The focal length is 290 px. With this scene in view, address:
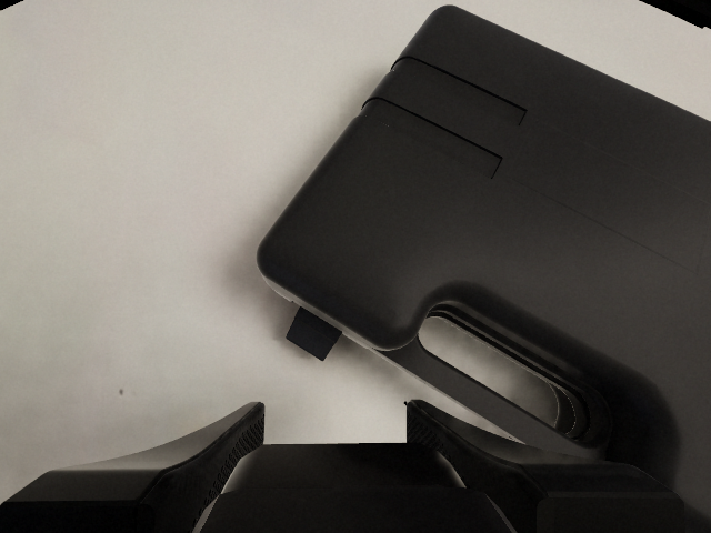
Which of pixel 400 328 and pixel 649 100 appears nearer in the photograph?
pixel 400 328

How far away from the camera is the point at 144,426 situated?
15.0 centimetres

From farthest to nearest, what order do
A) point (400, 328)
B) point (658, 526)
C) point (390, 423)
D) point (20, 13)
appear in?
point (20, 13)
point (390, 423)
point (400, 328)
point (658, 526)

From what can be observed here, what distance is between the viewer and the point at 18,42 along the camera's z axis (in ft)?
0.694

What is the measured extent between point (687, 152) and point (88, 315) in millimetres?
348

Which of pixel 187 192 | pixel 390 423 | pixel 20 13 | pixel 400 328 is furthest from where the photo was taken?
pixel 20 13

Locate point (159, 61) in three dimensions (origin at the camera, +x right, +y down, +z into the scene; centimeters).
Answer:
(-15.7, -16.4, 22.1)

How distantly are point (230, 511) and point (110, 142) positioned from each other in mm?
266

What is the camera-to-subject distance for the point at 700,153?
172 millimetres

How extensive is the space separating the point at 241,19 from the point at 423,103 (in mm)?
201

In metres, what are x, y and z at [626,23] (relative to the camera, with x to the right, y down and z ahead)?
(0.249, -0.225, 0.292)

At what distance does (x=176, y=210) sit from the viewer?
188mm

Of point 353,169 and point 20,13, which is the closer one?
point 353,169

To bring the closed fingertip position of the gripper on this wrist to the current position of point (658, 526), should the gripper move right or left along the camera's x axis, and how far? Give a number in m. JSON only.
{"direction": "right", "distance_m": 0.051}

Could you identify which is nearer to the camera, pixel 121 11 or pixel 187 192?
pixel 187 192

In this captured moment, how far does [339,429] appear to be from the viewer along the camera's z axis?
0.534 ft

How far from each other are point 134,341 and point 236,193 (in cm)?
11.1

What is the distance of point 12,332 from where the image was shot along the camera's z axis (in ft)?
0.506

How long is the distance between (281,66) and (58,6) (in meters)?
0.198

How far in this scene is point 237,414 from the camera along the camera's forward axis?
3.54 inches

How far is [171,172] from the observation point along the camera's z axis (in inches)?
7.68

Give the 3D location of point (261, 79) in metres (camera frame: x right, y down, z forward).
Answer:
(-0.076, -0.149, 0.227)

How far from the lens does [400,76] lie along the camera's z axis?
166 millimetres

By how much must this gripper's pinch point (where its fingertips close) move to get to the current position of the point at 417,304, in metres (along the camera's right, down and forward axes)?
(0.034, -0.044, 0.018)

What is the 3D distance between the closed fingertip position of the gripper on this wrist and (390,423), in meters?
0.068

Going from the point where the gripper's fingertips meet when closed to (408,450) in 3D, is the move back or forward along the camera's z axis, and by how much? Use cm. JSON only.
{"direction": "back", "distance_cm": 8.4}
